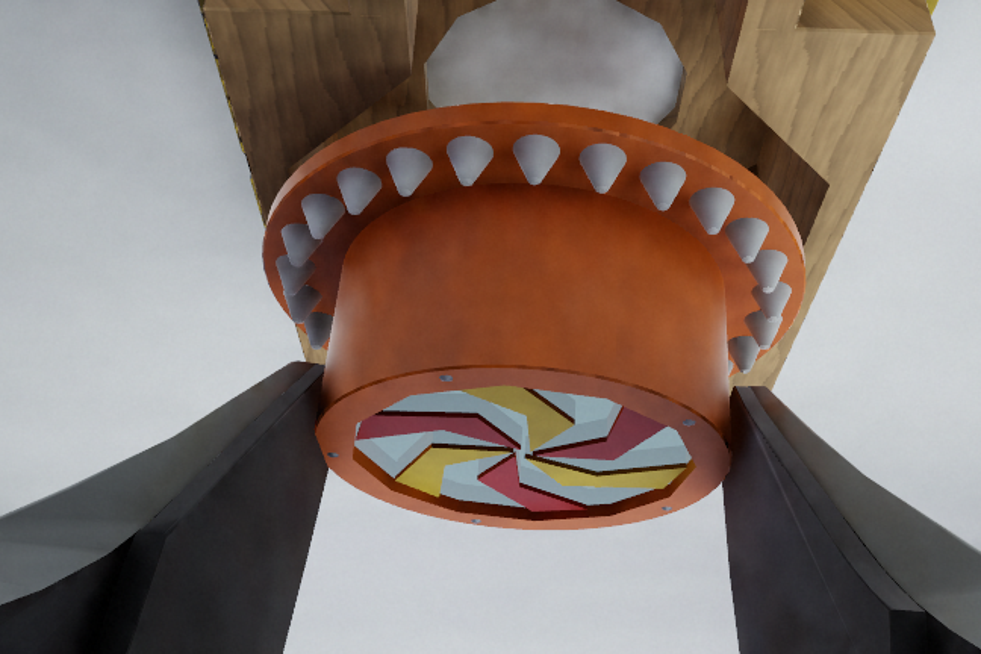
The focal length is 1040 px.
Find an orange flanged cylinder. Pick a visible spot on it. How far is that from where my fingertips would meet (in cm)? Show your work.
Where the fingertips would meet: at (528, 365), depth ≈ 14.1 cm
Orange flanged cylinder: at (448, 329), depth ≈ 12.2 cm
Forward = object depth − fingertip depth = 12.2 − 14.1 = -1.9 cm
Right of the fingertips ≈ -0.9 cm
Down from the fingertips ≈ -0.5 cm
Distance = √(forward² + right² + down²) = √((-1.9)² + (-0.9)² + (-0.5)²) = 2.2 cm
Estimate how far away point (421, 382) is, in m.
0.12
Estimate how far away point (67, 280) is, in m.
0.24
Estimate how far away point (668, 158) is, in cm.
12.6
